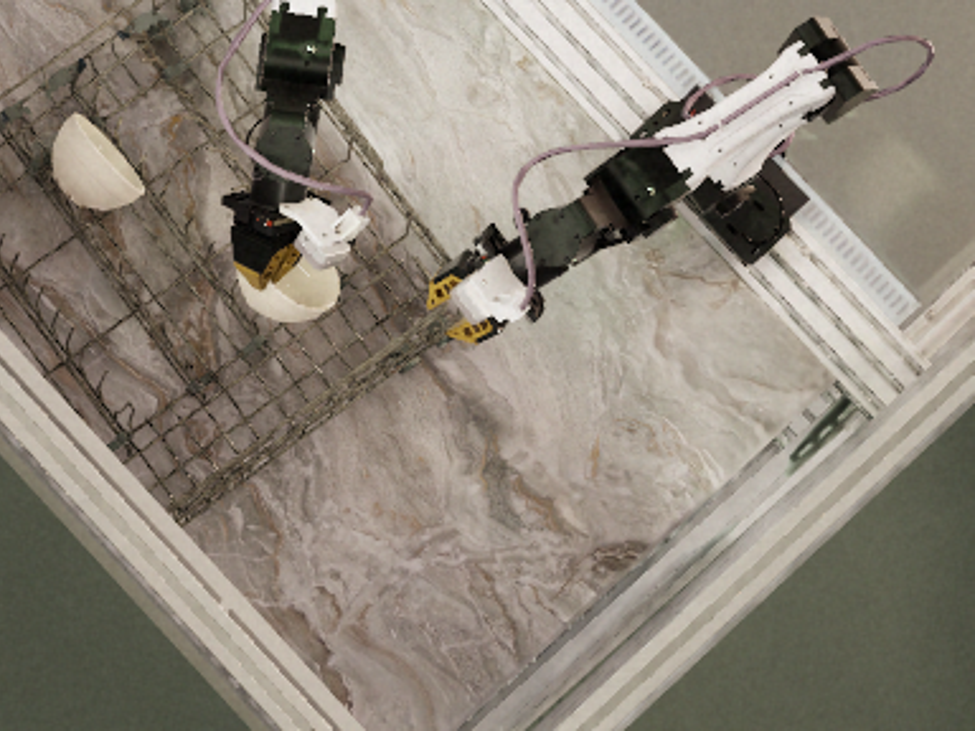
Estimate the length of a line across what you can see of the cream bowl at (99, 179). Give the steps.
Actual size ~ 10.3 cm
Edges: (57, 137), (125, 205)
Apparent size = sqrt((125 - 57)**2 + (205 - 137)**2) = 96 px
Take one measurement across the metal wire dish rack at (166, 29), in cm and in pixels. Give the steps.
Actual size ~ 50.2 cm
Edges: (48, 61), (309, 435)
Apparent size = sqrt((309 - 48)**2 + (435 - 61)**2) = 456 px
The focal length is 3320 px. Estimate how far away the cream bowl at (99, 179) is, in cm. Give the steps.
Depth = focal length * actual size / apparent size = 3320 * 10.3 / 96 = 356.2 cm
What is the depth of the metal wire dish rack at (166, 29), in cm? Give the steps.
Depth = focal length * actual size / apparent size = 3320 * 50.2 / 456 = 365.5 cm
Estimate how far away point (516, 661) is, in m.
3.654
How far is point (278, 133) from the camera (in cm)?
323.9
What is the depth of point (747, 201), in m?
3.697
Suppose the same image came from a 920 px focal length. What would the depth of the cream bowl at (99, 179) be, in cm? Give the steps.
Depth = focal length * actual size / apparent size = 920 * 10.3 / 96 = 98.7 cm
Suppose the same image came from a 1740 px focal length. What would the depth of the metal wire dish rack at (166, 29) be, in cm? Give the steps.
Depth = focal length * actual size / apparent size = 1740 * 50.2 / 456 = 191.6 cm
